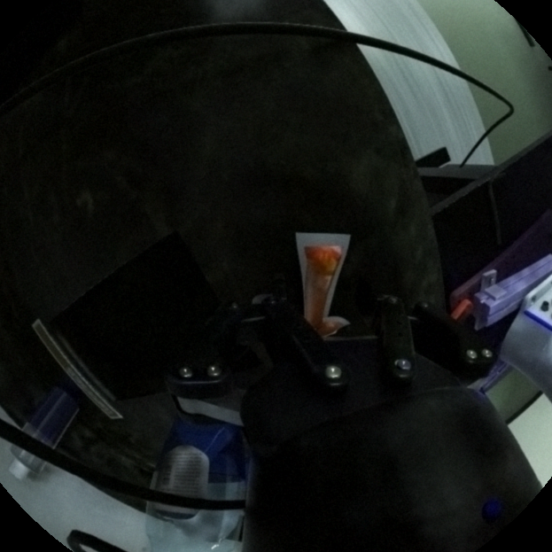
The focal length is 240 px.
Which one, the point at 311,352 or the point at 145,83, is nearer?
the point at 311,352

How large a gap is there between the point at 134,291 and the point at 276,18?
50.9 centimetres

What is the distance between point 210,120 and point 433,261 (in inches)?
7.93

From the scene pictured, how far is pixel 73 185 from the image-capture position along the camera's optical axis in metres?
0.14

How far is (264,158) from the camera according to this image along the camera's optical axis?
0.465 ft

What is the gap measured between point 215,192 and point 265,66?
0.10 meters

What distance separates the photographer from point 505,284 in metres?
0.28

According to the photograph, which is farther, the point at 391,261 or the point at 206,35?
the point at 391,261

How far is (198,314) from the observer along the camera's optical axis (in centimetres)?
52.9

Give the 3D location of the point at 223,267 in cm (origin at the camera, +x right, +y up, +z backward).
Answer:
(-3.8, 0.6, -17.0)

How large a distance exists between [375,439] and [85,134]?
24.1cm

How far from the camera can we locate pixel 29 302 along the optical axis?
186mm

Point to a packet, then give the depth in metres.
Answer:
(323, 275), 0.162 metres

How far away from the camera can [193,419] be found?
0.08 m

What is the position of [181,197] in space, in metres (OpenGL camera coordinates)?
(-0.066, 0.054, -0.150)

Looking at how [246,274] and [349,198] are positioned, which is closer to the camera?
[349,198]

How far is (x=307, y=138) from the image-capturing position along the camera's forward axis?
0.14m

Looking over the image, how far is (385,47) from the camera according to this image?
0.11m
